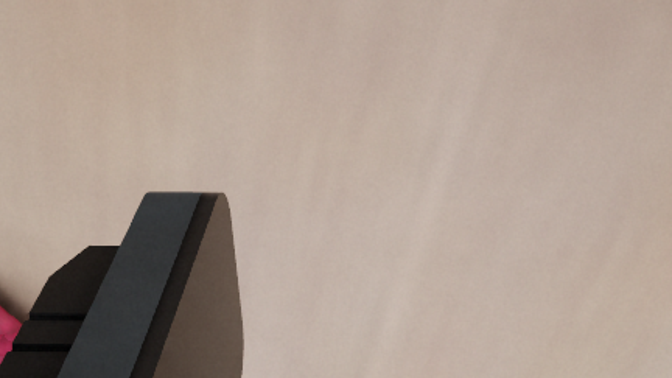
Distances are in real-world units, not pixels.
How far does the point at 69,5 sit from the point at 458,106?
11.9 cm

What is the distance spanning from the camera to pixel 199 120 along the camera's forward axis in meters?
0.345

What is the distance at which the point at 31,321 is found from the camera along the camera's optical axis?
0.288 ft

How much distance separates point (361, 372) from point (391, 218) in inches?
3.16

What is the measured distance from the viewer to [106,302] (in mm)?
83

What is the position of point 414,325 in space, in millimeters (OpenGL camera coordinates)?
(29, -51, -395)

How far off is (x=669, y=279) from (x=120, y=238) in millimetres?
194

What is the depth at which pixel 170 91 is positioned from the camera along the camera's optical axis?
339mm

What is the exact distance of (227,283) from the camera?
101mm

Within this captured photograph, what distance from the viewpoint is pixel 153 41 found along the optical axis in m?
0.328

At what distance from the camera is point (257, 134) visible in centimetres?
34.6

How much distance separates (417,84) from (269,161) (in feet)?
0.187

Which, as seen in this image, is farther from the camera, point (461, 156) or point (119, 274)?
point (461, 156)

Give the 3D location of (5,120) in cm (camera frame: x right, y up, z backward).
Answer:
(-10.5, 2.2, -35.2)

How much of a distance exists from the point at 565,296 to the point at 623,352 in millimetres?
38

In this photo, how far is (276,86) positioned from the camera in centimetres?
33.4

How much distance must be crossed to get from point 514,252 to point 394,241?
4.2 cm

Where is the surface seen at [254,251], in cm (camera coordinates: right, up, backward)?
(-2.9, -2.2, -37.9)

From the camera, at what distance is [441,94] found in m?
0.330
